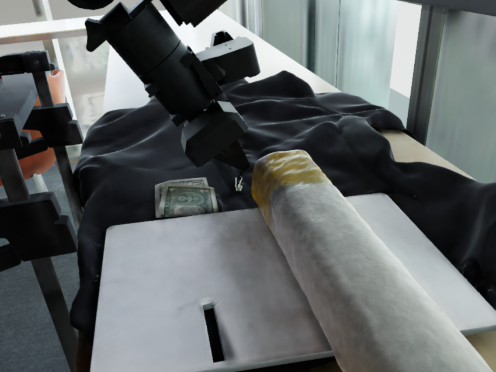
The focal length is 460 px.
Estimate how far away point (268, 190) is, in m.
0.425
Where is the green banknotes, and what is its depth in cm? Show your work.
Pixel: (177, 193)
Edge pixels: (154, 199), (215, 195)
Size in pixels = √((215 − 154)² + (199 − 195)²) = 61 px
True size ≈ 6.8 cm
Depth = focal length × true size / size in pixels = 460 × 6.8 / 61 = 51.3 cm
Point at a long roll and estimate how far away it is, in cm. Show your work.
Pixel: (385, 309)
Edge pixels: (330, 344), (411, 276)
Size in pixels = √((411 − 330)² + (344 − 276)²) = 106 px
True size ≈ 6.8 cm
Depth = focal length × true size / size in pixels = 460 × 6.8 / 106 = 29.5 cm
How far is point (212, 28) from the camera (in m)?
1.649
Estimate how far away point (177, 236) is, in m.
0.452
